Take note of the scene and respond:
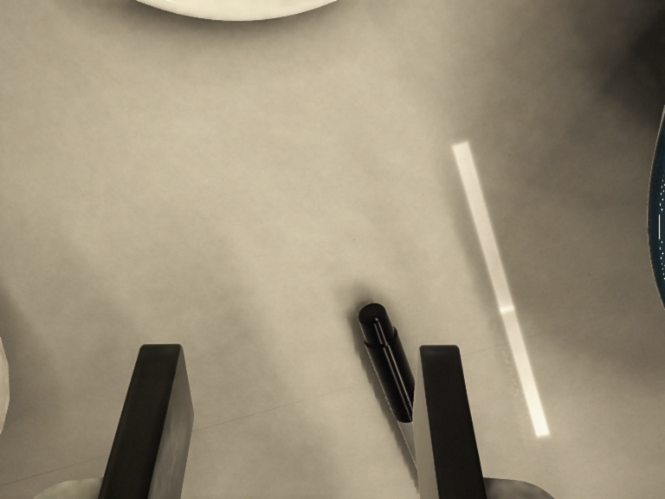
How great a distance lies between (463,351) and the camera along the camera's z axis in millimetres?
267

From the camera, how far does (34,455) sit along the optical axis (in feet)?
0.98

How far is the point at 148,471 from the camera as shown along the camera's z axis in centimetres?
11.1

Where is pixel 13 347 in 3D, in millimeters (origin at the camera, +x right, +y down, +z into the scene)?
(-114, 35, 267)

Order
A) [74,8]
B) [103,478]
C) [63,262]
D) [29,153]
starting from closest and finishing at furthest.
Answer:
[103,478] < [74,8] < [29,153] < [63,262]

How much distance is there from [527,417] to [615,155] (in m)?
0.11

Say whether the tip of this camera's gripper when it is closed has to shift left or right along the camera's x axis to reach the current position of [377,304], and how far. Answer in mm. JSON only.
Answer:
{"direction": "right", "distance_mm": 21}

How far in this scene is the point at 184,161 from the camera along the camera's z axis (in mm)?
224

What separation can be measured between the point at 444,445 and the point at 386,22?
12.5 centimetres

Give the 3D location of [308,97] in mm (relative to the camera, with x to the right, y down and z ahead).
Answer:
(-7, -43, 212)

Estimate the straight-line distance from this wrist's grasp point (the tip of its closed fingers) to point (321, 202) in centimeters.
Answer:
9.9

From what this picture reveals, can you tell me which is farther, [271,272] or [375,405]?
[375,405]

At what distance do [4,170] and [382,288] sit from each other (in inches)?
4.88

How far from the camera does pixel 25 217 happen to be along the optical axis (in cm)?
23.6

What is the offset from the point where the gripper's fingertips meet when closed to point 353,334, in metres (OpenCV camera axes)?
(0.013, 0.007, 0.122)

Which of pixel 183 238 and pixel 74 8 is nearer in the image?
pixel 74 8

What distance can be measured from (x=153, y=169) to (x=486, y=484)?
0.490 feet

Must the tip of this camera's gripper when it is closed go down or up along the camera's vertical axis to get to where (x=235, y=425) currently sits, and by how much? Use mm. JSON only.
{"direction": "down", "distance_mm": 45}

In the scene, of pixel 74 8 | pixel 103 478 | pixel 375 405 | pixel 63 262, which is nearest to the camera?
pixel 103 478

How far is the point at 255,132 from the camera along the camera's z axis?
21.9 cm

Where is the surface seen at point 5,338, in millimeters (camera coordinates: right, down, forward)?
(-115, 31, 265)

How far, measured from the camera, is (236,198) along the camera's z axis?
232 mm

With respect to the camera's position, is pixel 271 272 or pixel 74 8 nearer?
pixel 74 8

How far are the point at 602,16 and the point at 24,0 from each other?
0.15 metres

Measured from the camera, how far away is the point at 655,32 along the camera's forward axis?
0.20 meters

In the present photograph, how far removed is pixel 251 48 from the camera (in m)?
0.20

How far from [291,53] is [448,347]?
0.353 feet
